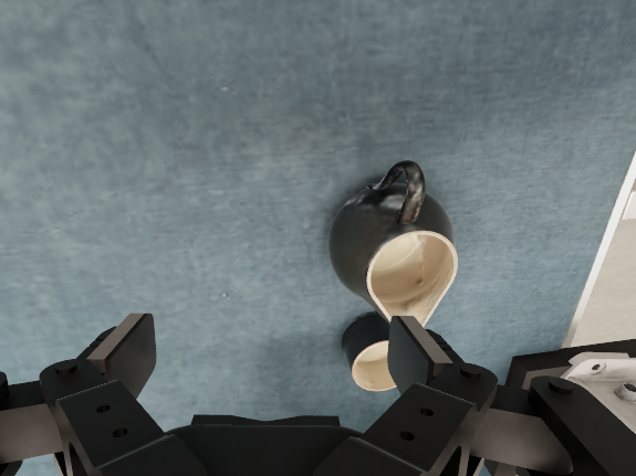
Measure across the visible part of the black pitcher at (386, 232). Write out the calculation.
True size ≈ 9.3 cm
Edges: (357, 194), (439, 301)
Size in the image = √((439 - 357)² + (301 - 194)²) = 135 px
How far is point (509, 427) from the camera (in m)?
0.09
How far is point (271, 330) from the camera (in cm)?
36.0
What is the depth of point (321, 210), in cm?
31.0
